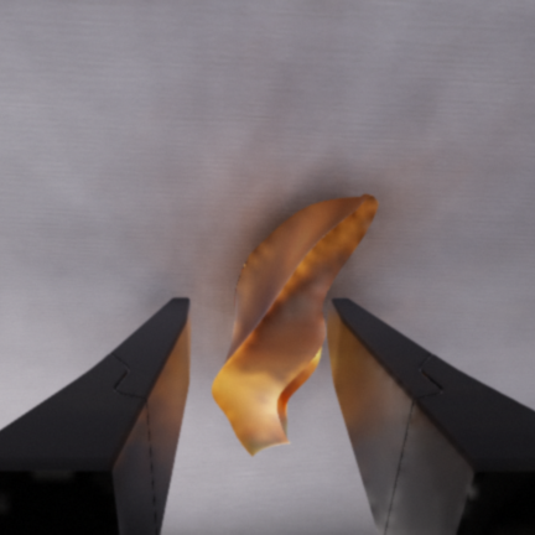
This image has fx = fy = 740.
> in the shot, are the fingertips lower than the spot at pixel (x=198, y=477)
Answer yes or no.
no
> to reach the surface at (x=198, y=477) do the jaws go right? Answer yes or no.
no
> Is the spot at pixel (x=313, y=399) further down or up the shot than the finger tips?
down
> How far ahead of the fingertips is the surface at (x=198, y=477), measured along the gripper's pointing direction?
1.3 in
